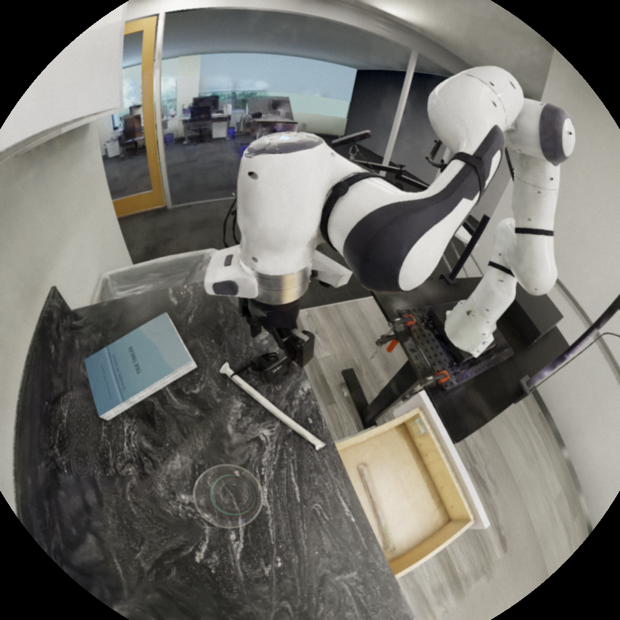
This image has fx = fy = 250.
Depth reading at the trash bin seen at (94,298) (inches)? 24.4in
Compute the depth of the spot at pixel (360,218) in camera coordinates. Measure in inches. 7.9in
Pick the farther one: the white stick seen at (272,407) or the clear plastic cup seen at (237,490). the white stick
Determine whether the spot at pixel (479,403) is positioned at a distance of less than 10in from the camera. no
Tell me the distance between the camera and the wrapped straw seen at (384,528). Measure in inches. 15.1in
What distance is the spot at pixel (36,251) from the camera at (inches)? 12.5in
